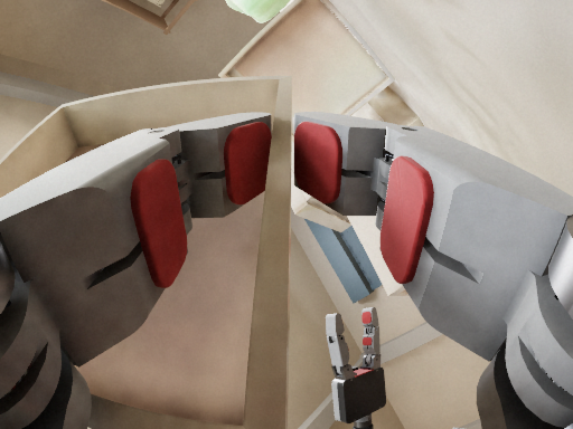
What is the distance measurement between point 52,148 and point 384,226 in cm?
24.4

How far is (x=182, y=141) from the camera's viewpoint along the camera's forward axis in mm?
94

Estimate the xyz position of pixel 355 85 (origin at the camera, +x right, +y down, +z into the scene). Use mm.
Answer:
(113, -211, 429)

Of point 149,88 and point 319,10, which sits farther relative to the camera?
point 319,10

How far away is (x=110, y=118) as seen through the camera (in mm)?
192

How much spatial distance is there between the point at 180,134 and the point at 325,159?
53 millimetres

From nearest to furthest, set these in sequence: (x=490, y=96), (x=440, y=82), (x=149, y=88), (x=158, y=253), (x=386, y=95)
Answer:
(x=158, y=253)
(x=490, y=96)
(x=149, y=88)
(x=440, y=82)
(x=386, y=95)

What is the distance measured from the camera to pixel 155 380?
0.278ft

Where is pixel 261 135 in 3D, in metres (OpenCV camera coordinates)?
(-0.010, -0.032, 0.114)

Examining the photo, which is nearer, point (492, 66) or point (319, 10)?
point (492, 66)

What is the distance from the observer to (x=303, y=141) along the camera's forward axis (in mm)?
116

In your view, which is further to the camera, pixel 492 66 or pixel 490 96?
pixel 490 96

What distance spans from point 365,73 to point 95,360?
0.482 m

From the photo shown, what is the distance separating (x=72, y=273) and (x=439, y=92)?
0.326m

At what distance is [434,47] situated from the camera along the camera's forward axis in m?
0.178

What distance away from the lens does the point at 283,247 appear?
0.076 metres

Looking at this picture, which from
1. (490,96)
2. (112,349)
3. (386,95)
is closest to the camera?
(112,349)

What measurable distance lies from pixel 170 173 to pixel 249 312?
0.063 metres

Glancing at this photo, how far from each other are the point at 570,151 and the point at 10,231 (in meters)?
0.204

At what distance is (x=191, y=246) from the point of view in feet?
0.427

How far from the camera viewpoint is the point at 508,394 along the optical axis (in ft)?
0.107

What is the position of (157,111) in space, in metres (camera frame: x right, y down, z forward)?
(-0.096, -0.077, 0.190)

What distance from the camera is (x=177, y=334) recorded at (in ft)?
0.323
